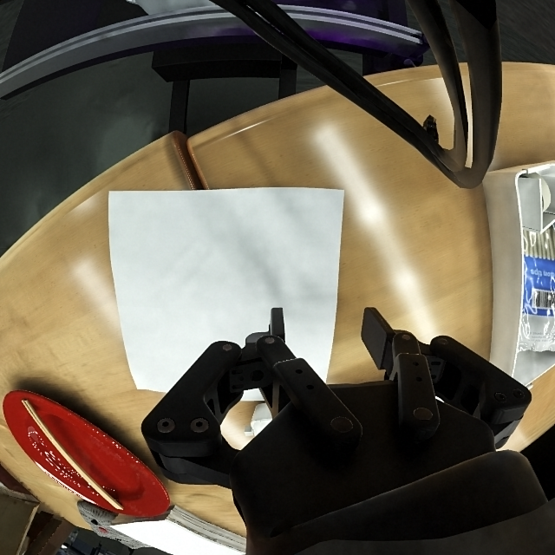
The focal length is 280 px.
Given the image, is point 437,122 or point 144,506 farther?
point 144,506

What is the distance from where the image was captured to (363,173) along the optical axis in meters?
0.16

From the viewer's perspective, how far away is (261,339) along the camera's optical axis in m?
0.12

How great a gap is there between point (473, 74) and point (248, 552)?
3.10 inches

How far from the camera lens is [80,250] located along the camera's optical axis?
173mm

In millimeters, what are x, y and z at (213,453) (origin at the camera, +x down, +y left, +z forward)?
(51, 18, 67)

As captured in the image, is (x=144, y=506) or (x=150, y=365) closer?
(x=150, y=365)

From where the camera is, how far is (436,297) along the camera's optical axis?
0.628 ft

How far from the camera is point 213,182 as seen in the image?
0.16m

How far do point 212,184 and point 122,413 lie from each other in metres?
0.23

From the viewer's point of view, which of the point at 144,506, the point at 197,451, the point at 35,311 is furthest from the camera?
the point at 144,506

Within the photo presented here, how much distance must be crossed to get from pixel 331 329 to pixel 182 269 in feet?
0.37

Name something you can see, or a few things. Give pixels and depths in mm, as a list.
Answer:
- wooden chopsticks [88,478]: 235 mm

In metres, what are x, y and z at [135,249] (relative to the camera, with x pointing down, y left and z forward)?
(-0.019, 0.098, 0.173)

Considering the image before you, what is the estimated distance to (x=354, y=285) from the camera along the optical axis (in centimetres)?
18.7

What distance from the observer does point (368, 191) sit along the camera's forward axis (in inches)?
6.57

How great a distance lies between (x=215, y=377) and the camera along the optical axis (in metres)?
0.09

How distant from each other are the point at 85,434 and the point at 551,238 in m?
0.52
